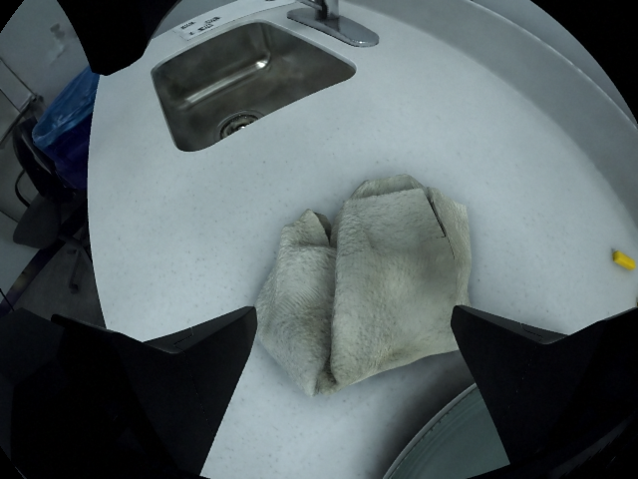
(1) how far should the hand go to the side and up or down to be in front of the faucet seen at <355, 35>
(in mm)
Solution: right by 26 and up by 311
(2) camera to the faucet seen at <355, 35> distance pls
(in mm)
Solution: 327
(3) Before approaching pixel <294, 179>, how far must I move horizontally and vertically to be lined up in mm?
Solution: left by 46 and up by 63
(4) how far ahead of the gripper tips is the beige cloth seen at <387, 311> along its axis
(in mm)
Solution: 40
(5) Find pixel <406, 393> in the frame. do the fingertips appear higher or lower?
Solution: higher
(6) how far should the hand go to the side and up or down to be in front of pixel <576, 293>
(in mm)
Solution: right by 237 and down by 30
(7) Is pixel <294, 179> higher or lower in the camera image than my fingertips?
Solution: higher
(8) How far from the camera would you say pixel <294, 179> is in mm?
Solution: 232
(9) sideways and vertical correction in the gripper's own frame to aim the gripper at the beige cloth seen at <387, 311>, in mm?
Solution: right by 22 and down by 16
